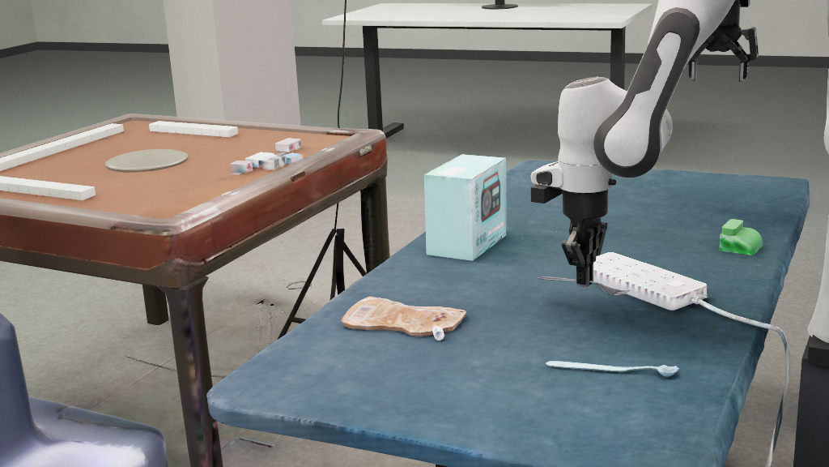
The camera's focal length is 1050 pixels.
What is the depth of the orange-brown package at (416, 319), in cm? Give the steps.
Real span ≈ 19.6 cm
Opposite edges: (347, 311), (458, 324)
Apparent span = √((458 - 347)² + (324 - 311)²) = 112 px
Depth = focal length × real span / apparent span = 1050 × 19.6 / 112 = 183.8 cm
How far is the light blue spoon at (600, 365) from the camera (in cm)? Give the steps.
Real span ≈ 19.0 cm
Opposite edges: (549, 361), (676, 371)
Apparent span = √((676 - 549)² + (371 - 361)²) = 127 px
Depth = focal length × real span / apparent span = 1050 × 19.0 / 127 = 157.1 cm
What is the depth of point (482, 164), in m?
2.101
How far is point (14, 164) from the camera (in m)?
2.858
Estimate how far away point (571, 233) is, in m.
1.723
